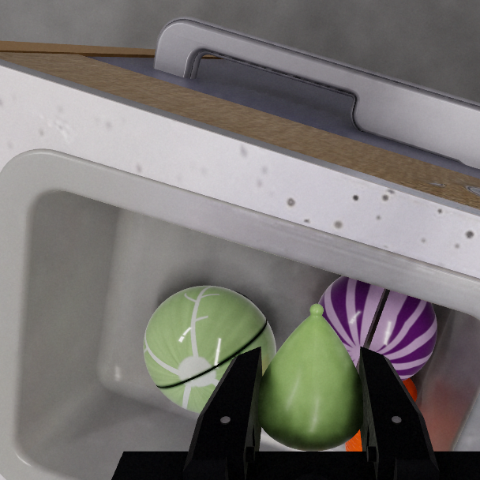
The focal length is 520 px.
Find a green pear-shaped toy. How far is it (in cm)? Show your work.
Pixel: (313, 376)
Endpoints: (281, 347), (336, 446)
Span in pixels = sqrt((336 - 281)^2 + (446 - 347)^2) = 113 px
Real span: about 3.4 cm
Distance from the camera = focal length * real span / span in pixels = 520 * 3.4 / 113 = 15.6 cm
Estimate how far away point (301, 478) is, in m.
0.114
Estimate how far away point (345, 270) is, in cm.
19.3
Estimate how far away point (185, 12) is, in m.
0.681
